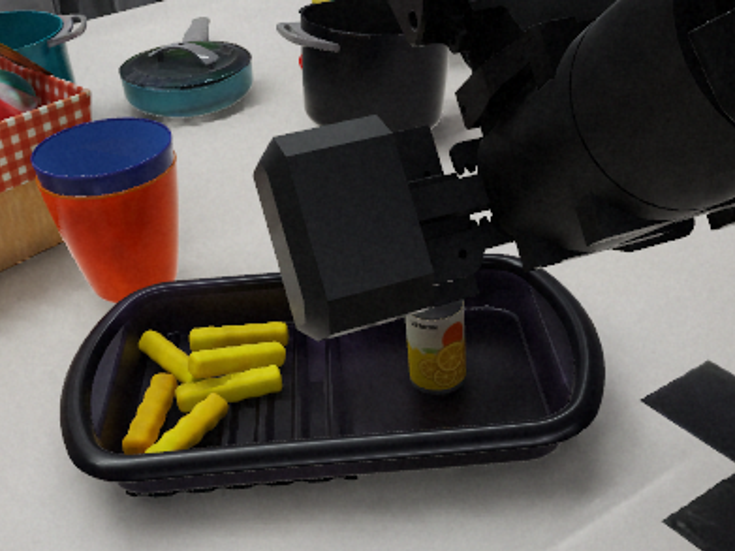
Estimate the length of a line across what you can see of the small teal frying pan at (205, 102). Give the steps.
Actual size ≈ 10.4 cm
Edges: (128, 101), (251, 84)
Size in the image = √((251 - 128)² + (101 - 84)²) = 124 px
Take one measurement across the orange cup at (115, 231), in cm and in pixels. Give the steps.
Actual size ≈ 6.4 cm
Edges: (64, 241), (178, 219)
Size in the image = √((178 - 64)² + (241 - 219)²) = 116 px
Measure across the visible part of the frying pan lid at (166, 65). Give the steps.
Actual size ≈ 11.0 cm
Edges: (122, 65), (247, 65)
Size in the image = 247 - 122 = 125 px
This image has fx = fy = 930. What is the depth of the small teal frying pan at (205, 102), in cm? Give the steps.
Distance from the camera = focal length · actual size / size in the image = 930 · 10.4 / 124 = 78.0 cm
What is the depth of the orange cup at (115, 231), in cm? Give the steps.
Distance from the camera = focal length · actual size / size in the image = 930 · 6.4 / 116 = 51.3 cm
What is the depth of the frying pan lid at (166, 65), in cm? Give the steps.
Distance from the camera = focal length · actual size / size in the image = 930 · 11.0 / 125 = 81.8 cm
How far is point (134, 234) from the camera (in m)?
0.514
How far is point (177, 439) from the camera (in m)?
0.426
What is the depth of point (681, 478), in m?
0.407
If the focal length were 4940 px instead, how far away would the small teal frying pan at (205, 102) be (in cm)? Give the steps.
Distance from the camera = focal length · actual size / size in the image = 4940 · 10.4 / 124 = 414.3 cm
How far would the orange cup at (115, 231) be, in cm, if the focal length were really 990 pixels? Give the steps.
Distance from the camera = focal length · actual size / size in the image = 990 · 6.4 / 116 = 54.6 cm
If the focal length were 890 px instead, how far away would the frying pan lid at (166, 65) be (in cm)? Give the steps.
Distance from the camera = focal length · actual size / size in the image = 890 · 11.0 / 125 = 78.3 cm
